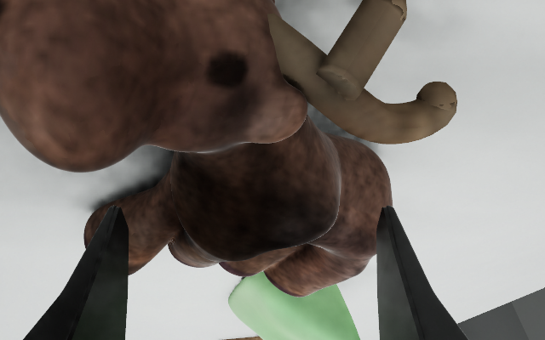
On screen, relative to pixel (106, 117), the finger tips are lower.
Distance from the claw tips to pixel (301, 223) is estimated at 2.1 centimeters.
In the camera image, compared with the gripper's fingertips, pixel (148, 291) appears lower.
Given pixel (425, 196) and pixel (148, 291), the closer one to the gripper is pixel (425, 196).
